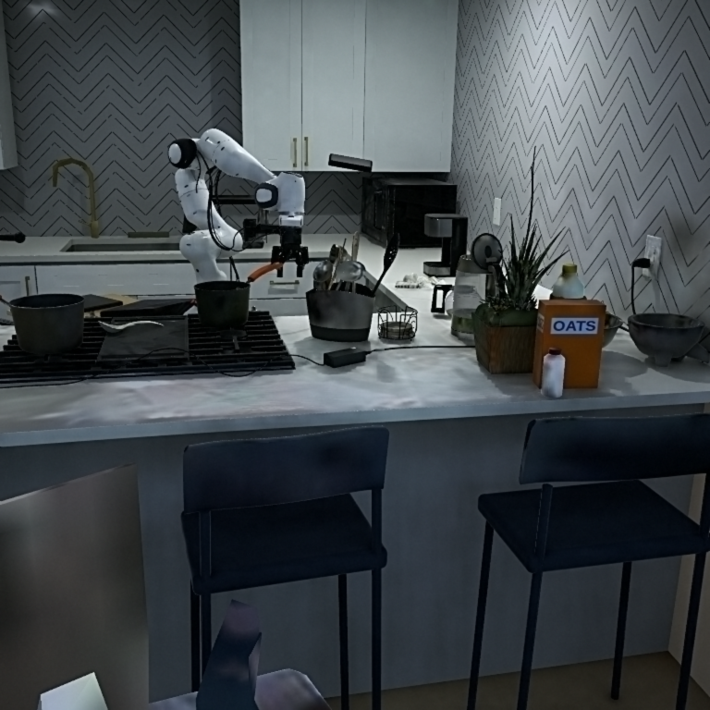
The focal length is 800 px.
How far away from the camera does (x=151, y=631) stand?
2.05 metres

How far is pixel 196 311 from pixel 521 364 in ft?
4.46

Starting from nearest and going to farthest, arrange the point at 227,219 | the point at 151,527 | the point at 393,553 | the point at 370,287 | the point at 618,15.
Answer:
the point at 151,527
the point at 393,553
the point at 618,15
the point at 370,287
the point at 227,219

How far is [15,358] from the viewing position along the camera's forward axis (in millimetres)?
2054

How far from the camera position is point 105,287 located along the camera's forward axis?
12.647 ft

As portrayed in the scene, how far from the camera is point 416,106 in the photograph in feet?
13.76

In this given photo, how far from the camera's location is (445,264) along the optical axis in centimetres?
341.1

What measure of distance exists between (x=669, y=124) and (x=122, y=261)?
2.56 m

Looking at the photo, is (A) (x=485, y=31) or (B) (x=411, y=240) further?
(B) (x=411, y=240)

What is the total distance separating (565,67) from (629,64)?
46.0 centimetres

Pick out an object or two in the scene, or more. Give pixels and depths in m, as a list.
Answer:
- large dark pot [55, 335]: 2.062 m
- stone mortar [674, 339]: 2.125 m
- black stovetop grate [263, 335]: 2.299 m
- bar stool [631, 531]: 1.807 m
- green potted plant [515, 315]: 2.047 m

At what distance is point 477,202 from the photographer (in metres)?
3.93

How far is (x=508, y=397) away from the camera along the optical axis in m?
1.92

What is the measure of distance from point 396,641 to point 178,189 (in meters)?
1.73

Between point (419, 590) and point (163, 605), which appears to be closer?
point (163, 605)

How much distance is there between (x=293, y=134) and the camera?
13.474 feet

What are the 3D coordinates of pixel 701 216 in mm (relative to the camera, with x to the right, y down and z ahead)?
(958, -383, 2204)

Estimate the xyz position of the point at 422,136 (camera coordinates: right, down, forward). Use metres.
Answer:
(0.357, -1.165, 4.244)
